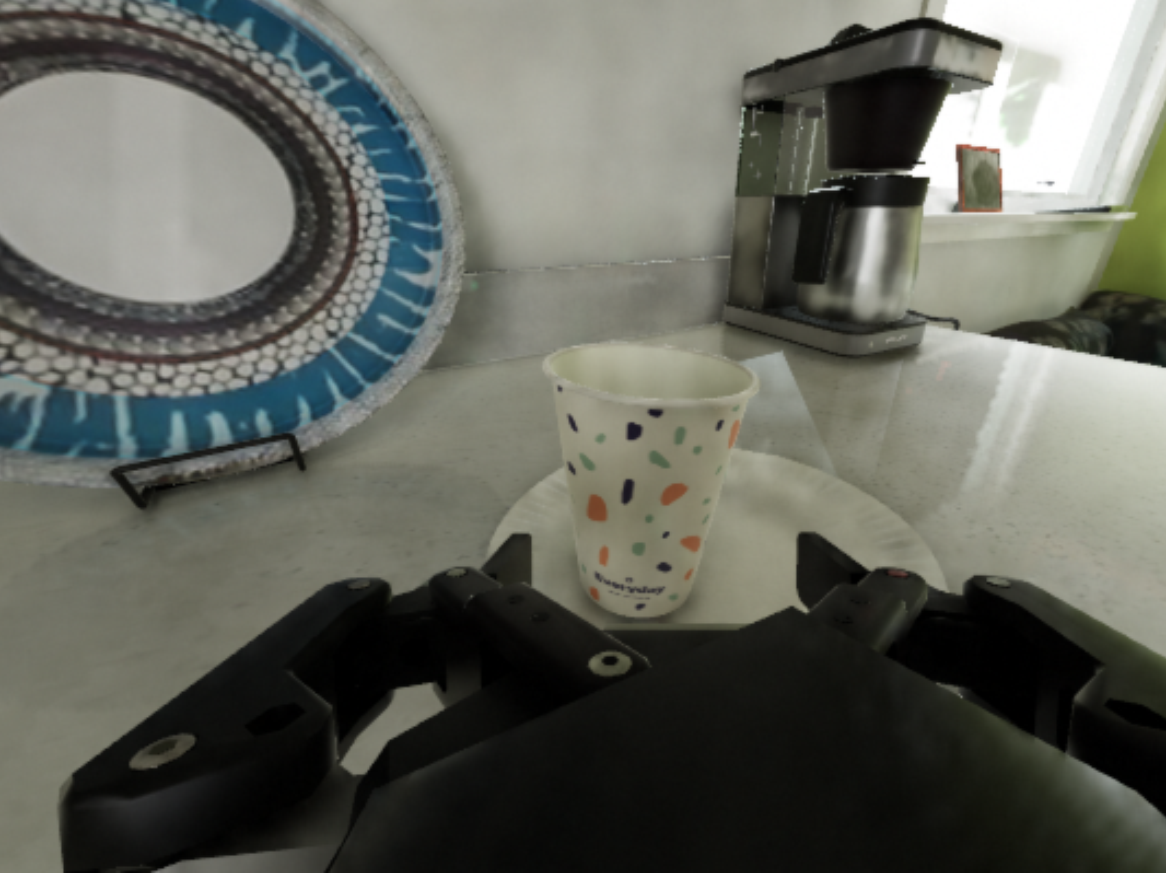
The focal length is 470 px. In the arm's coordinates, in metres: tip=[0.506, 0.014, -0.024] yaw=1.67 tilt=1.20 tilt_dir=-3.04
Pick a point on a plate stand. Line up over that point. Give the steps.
Plate stand: at (125, 486)
Going straight down, the gripper lands at: (659, 664)
Offset right in the picture ≈ -0.320 m
Offset up in the picture ≈ 0.110 m
Picture right, in the arm's axes = (cos(yaw), sin(yaw)) = (cos(1.67), sin(1.67)) = (-0.099, 0.995)
Picture up, in the arm's axes = (-sin(yaw), cos(yaw)) = (-0.995, -0.099)
Move = offset right × picture right + offset up × picture up = -0.320 × (-0.099, 0.995) + 0.110 × (-0.995, -0.099) = (-0.078, -0.329) m
Goal = tip + move = (0.506, 0.014) + (-0.078, -0.329) = (0.428, -0.315) m
Length of the move = √((-0.078)² + (-0.329)²) = 0.338 m
Lined up before the move (within 0.02 m)? 0.338 ≥ 0.02, so no
